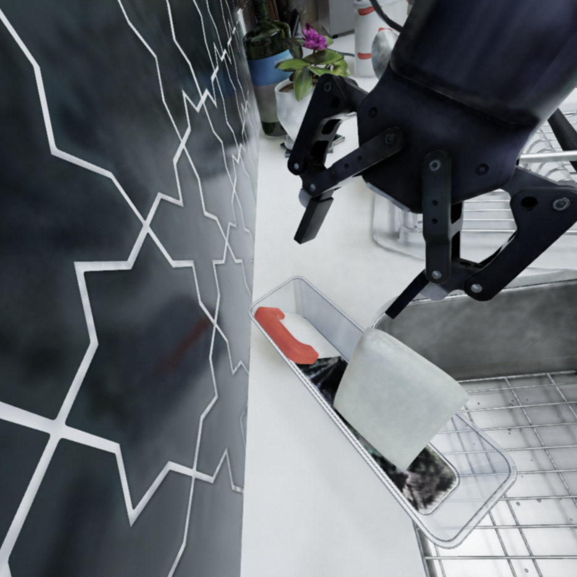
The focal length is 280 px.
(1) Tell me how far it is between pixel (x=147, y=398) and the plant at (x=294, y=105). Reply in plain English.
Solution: Taking depth into account, pixel (x=147, y=398) and the plant at (x=294, y=105) are 579 millimeters apart.
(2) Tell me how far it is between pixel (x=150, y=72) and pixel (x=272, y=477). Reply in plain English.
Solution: Taking depth into account, pixel (x=150, y=72) and pixel (x=272, y=477) are 331 millimeters apart.
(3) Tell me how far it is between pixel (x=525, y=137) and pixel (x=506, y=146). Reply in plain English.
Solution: Taking depth into account, pixel (x=525, y=137) and pixel (x=506, y=146) are 6 millimeters apart.
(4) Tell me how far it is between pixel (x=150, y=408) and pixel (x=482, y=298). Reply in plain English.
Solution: Taking depth into account, pixel (x=150, y=408) and pixel (x=482, y=298) are 176 millimeters apart.
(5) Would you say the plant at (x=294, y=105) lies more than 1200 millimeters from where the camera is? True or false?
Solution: False.
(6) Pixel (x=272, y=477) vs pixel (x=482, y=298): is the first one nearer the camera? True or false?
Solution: False.
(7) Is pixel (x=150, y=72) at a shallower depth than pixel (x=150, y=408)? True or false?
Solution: False.
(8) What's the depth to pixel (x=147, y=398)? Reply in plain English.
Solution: The camera sees pixel (x=147, y=398) at a depth of 135 millimeters.
